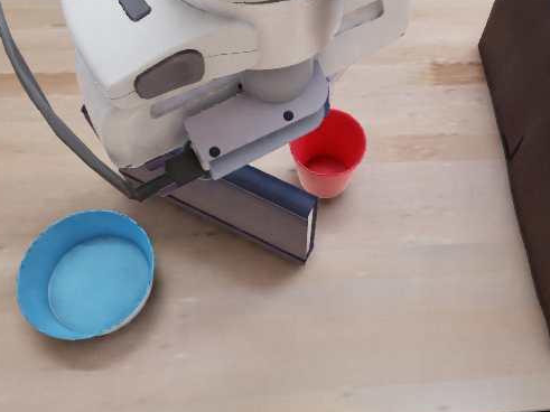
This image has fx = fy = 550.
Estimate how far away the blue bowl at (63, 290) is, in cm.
51.4
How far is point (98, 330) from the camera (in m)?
0.516
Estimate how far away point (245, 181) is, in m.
0.450
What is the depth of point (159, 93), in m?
0.245
